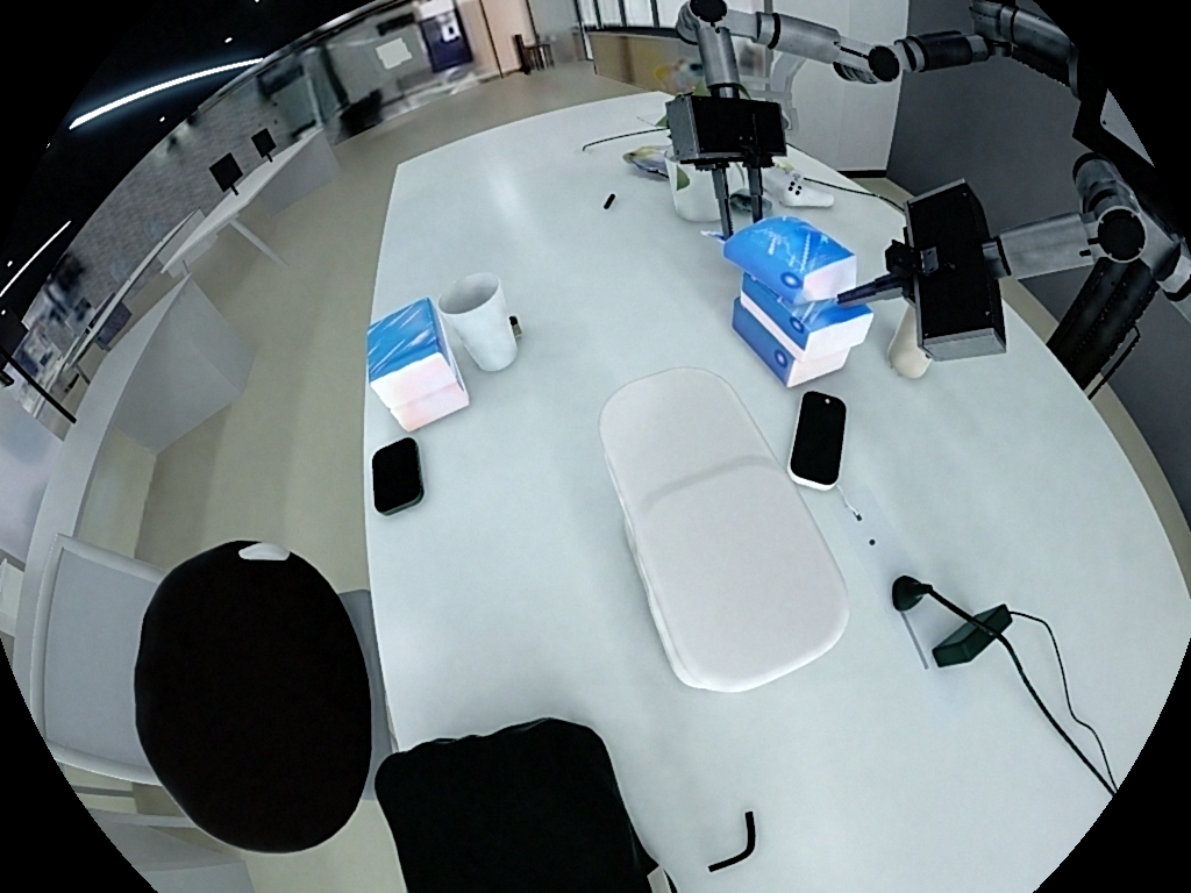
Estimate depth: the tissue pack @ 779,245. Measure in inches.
Approximately 16.0 in.
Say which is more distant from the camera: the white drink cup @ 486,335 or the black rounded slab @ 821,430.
I'd go with the white drink cup.
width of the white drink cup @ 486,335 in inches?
Somewhere near 2.9 in.
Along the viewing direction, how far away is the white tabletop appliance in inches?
That's 7.8 in.
